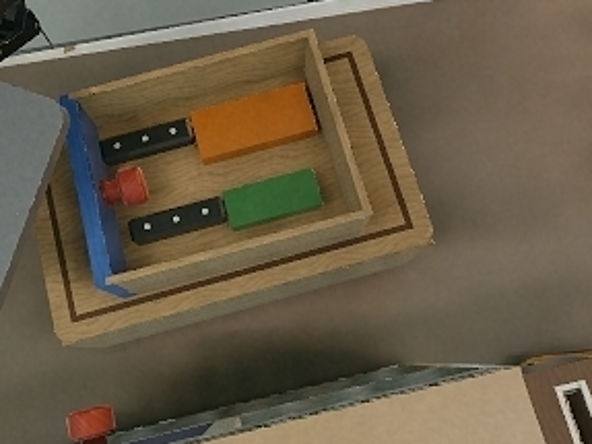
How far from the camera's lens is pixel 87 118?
1.336ft

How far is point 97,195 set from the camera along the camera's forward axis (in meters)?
0.372

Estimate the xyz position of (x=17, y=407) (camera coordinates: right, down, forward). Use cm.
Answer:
(-31.3, 20.8, 48.9)

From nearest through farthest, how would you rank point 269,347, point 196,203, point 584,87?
point 196,203
point 269,347
point 584,87

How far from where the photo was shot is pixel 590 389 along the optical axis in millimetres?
293

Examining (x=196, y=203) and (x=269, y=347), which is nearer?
(x=196, y=203)

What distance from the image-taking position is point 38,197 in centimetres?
31.8

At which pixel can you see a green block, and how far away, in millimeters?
(275,207), 404 millimeters

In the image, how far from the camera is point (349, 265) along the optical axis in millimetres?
438

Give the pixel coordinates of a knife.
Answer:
(170, 226)

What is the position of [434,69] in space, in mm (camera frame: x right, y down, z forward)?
(159, -180, 625)

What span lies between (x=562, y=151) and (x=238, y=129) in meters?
0.388

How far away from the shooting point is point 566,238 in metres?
0.566

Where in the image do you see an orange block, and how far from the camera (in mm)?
[209, 124], 421 mm

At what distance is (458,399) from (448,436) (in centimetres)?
2.2

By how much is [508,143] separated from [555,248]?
130 mm

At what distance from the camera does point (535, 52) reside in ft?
2.054

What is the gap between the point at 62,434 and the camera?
48.5 cm

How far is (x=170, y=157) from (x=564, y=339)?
1.472ft
